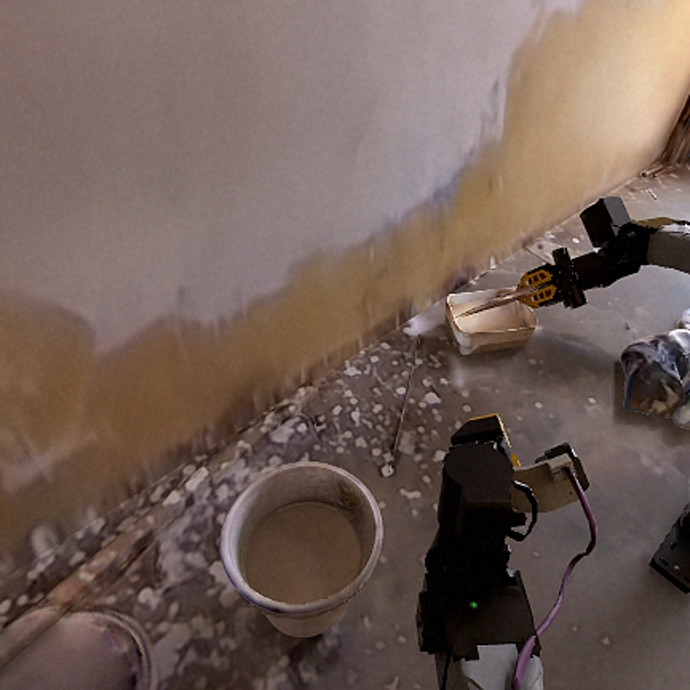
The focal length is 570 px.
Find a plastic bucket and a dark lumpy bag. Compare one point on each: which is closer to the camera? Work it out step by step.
Plastic bucket: pixel (318, 539), depth ≈ 73.1 cm
Dark lumpy bag: pixel (644, 356), depth ≈ 111.3 cm
Comparison: 73.1 < 111.3
Closer to the camera: plastic bucket
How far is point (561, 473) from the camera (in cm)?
51.8
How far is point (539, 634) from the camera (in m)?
0.42
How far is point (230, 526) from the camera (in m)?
0.65
